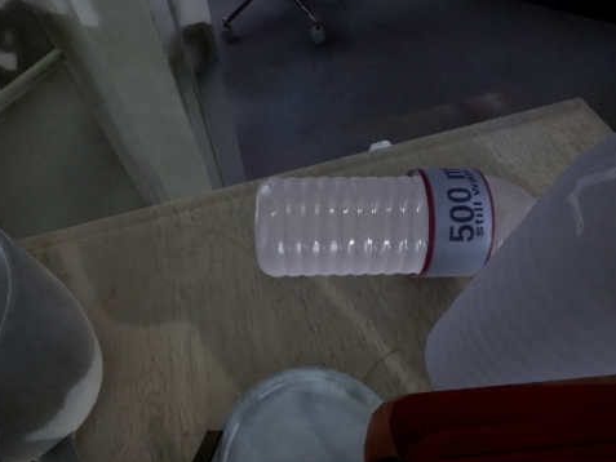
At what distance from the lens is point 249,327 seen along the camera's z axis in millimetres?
253

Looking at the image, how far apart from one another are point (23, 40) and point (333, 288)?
17.29 inches

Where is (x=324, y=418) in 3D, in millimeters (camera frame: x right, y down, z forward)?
(7, 79, 179)

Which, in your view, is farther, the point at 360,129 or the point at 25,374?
the point at 360,129

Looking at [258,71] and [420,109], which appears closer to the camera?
[420,109]

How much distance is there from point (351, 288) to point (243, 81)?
1.571m

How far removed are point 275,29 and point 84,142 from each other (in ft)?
4.905

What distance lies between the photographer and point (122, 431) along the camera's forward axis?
22.3 cm

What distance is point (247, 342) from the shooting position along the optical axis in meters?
0.248

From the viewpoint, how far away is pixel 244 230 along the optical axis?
28.7 cm

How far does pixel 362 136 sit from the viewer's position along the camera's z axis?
5.004 ft

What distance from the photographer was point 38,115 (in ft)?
1.646

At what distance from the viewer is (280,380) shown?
7.27 inches

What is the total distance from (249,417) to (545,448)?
17.4 centimetres

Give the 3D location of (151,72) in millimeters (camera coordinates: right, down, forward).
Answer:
(-170, -173, 462)

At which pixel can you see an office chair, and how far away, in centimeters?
(229, 31), 176.7 centimeters

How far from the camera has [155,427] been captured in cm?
22.4

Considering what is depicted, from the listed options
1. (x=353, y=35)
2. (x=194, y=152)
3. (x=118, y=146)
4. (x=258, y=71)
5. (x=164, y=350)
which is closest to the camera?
(x=164, y=350)
